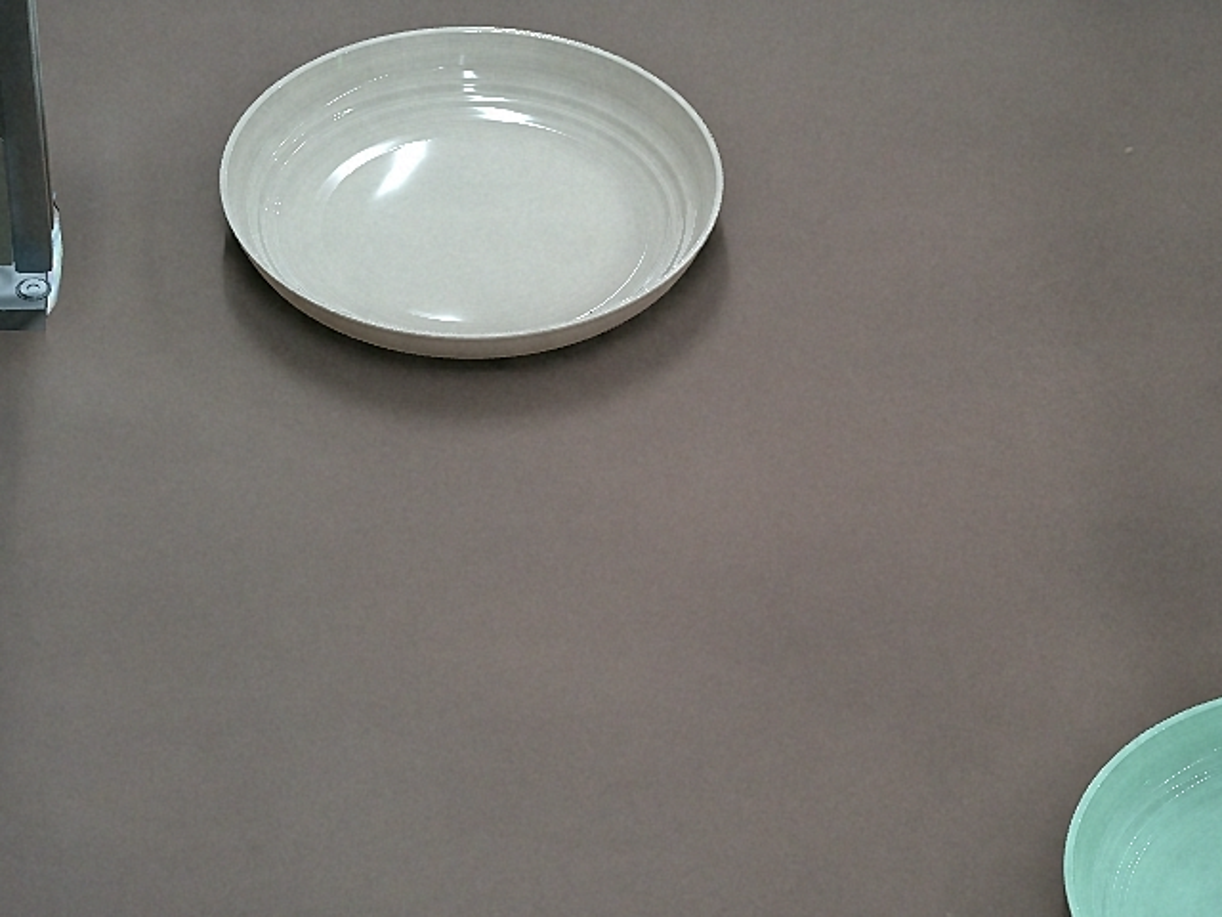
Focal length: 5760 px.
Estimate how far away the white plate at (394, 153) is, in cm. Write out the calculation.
Actual size ≈ 19.9 cm
Edge pixels: (220, 192), (723, 192)
Size in pixels = 723 − 220 = 503 px
Depth = focal length × actual size ÷ size in pixels = 5760 × 19.9 ÷ 503 = 227.9 cm
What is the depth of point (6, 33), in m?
2.176
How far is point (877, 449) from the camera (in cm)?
219.6
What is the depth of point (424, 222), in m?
2.284
